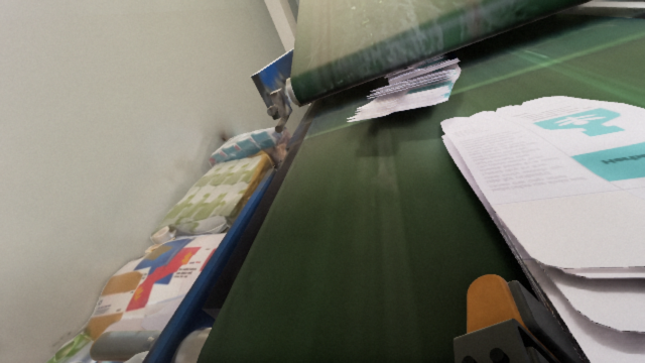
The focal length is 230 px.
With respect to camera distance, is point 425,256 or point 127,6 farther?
point 127,6

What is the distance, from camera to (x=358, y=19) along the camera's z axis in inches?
14.57

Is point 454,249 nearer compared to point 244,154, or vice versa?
point 454,249

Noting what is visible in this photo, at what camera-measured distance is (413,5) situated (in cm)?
32.7

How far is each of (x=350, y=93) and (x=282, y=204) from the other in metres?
0.34

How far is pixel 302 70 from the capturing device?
0.37m

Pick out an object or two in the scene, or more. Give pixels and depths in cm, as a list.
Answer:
- grey bottle [117,345]: 51.9 cm
- teal wrapped pack [245,148]: 114.1 cm

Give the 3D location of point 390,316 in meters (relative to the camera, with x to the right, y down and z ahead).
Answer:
(0.037, 0.072, 0.125)

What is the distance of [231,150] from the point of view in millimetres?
1173

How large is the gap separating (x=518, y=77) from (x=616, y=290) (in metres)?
0.30

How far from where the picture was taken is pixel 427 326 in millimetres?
115

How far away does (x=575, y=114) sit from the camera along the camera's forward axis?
166mm

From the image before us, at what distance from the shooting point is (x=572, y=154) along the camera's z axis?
13.2 centimetres

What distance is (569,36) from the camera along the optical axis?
30.9 cm

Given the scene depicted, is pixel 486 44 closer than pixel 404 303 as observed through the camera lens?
No

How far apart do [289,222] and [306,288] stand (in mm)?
76

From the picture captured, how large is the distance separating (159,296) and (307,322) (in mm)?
693

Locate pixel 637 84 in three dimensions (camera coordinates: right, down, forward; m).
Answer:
(0.260, -0.080, 0.192)
